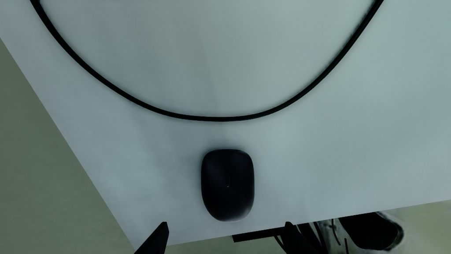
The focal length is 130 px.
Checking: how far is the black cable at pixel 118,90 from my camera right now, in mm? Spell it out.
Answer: One hundred forty-five millimetres
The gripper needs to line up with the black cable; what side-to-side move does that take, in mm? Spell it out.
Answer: Left one hundred eighteen millimetres
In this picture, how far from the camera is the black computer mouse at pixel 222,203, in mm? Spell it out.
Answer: One hundred fifty-eight millimetres
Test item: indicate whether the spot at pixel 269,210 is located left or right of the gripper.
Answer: Right
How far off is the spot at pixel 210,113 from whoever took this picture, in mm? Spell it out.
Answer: One hundred fifty-eight millimetres
